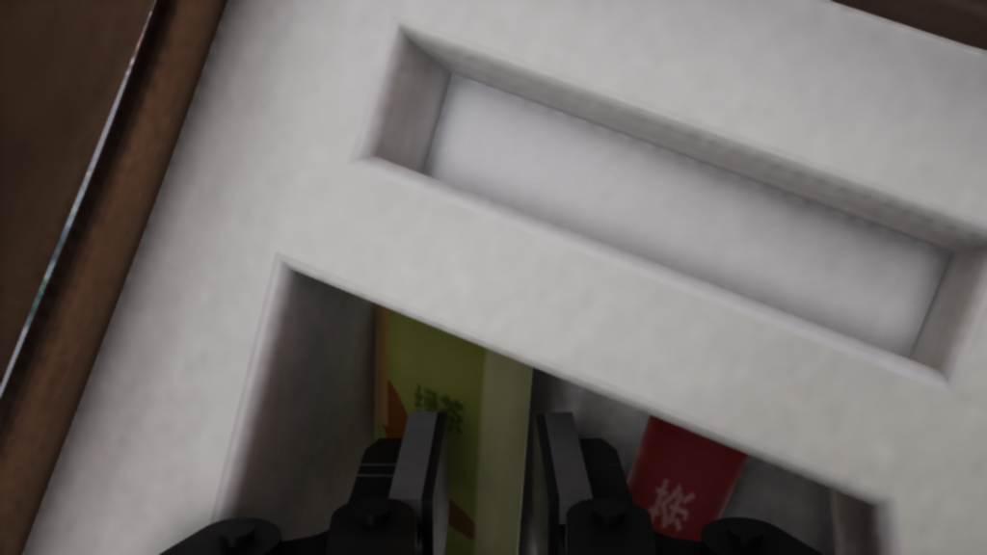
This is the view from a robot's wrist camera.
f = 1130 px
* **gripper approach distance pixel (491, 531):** 0.7 in
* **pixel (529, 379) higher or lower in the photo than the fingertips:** higher
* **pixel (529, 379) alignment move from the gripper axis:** right: 0.3 in; up: 0.6 in
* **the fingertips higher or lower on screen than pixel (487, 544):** higher
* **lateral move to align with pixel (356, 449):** left: 1.0 in
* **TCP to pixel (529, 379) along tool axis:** 0.2 in
